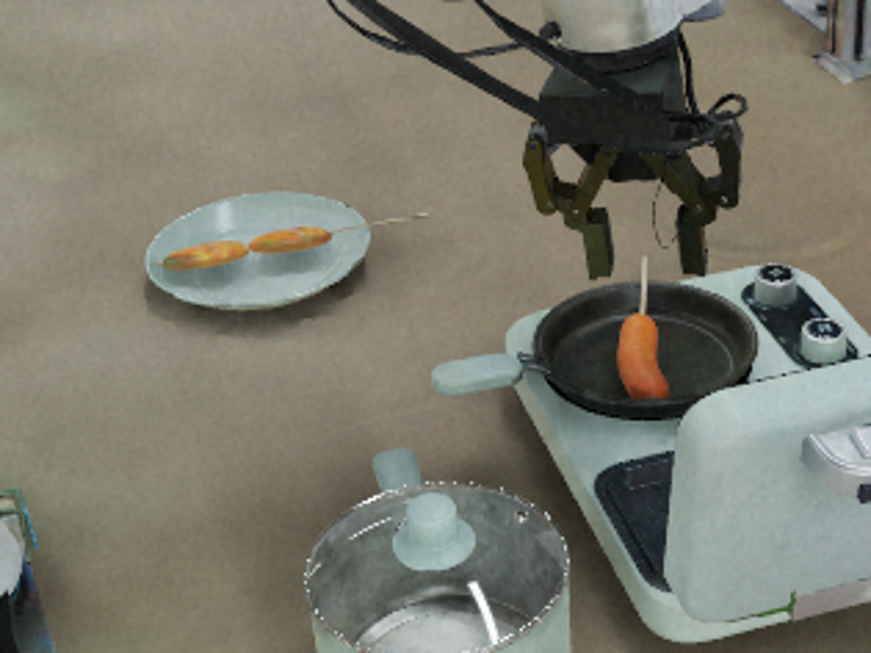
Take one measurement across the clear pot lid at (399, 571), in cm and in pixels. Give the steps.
Real size ~ 15.8 cm
Edges: (304, 571), (568, 571)
Size in pixels = 568 - 304 = 264 px
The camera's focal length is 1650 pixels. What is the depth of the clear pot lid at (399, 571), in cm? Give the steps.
Distance = focal length * real size / size in pixels = 1650 * 15.8 / 264 = 98.8 cm
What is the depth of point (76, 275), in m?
1.490
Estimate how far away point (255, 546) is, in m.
1.156
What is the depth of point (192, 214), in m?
1.520
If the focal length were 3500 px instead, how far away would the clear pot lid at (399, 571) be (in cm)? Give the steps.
Distance = focal length * real size / size in pixels = 3500 * 15.8 / 264 = 209.5 cm
